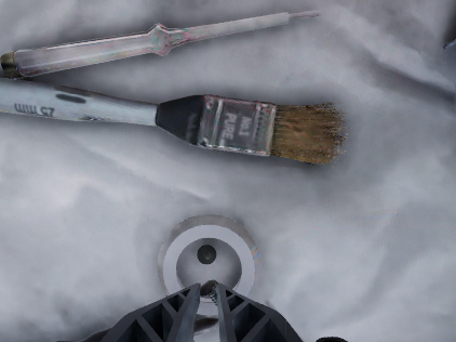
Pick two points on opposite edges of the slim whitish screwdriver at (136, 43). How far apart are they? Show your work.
Physical size ≈ 14.3 cm
Opposite edges: (1, 65), (320, 14)
Size in pixels = sqrt((320 - 1)^2 + (65 - 14)^2) = 323 px
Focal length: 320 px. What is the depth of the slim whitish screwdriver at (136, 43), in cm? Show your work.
Distance = focal length * physical size / size in pixels = 320 * 14.3 / 323 = 14.2 cm
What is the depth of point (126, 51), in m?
0.14
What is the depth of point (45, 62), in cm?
14.1
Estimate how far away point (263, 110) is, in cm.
14.4
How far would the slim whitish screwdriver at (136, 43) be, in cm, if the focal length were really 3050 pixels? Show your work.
Distance = focal length * physical size / size in pixels = 3050 * 14.3 / 323 = 135.0 cm
